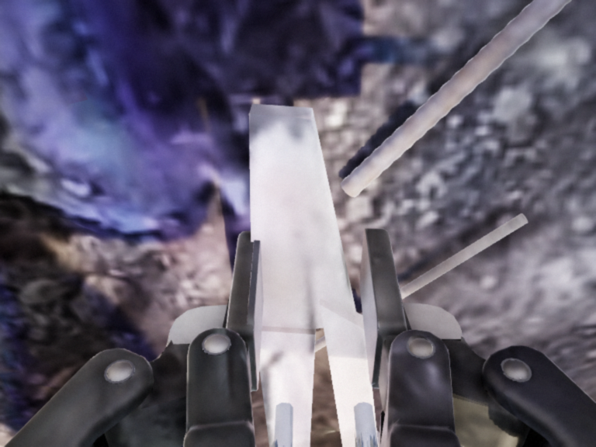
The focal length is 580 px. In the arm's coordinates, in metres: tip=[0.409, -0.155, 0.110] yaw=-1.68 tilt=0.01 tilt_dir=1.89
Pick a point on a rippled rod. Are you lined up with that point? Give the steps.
Rippled rod: pixel (421, 119)
Going straight down, the gripper lands at: (310, 122)
Offset right in the picture ≈ 0.041 m
Offset up in the picture ≈ 0.006 m
Picture right, in the arm's axes = (cos(yaw), sin(yaw)) = (cos(-1.68), sin(-1.68)) = (-0.109, -0.994)
Picture up, in the arm's axes = (-sin(yaw), cos(yaw)) = (0.994, -0.109)
Move = offset right · picture right + offset up · picture up = 0.041 · (-0.109, -0.994) + 0.006 · (0.994, -0.109) = (0.001, -0.041) m
Target = tip + move = (0.409, -0.155) + (0.001, -0.041) = (0.410, -0.196) m
Length of the move = √(0.001² + (-0.041)²) = 0.041 m
Lined up (within 0.02 m)? 0.041 ≥ 0.02, so no
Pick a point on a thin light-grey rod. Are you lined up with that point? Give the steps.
Thin light-grey rod: pixel (501, 231)
Going straight down, the gripper lands at: (310, 122)
Offset right in the picture ≈ 0.081 m
Offset up in the picture ≈ -0.045 m
Picture right, in the arm's axes = (cos(yaw), sin(yaw)) = (cos(-1.68), sin(-1.68)) = (-0.109, -0.994)
Picture up, in the arm's axes = (-sin(yaw), cos(yaw)) = (0.994, -0.109)
Move = offset right · picture right + offset up · picture up = 0.081 · (-0.109, -0.994) + (-0.045) · (0.994, -0.109) = (-0.054, -0.076) m
Target = tip + move = (0.409, -0.155) + (-0.054, -0.076) = (0.355, -0.231) m
Length of the move = √((-0.054)² + (-0.076)²) = 0.093 m
Lined up (within 0.02 m)? 0.093 ≥ 0.02, so no
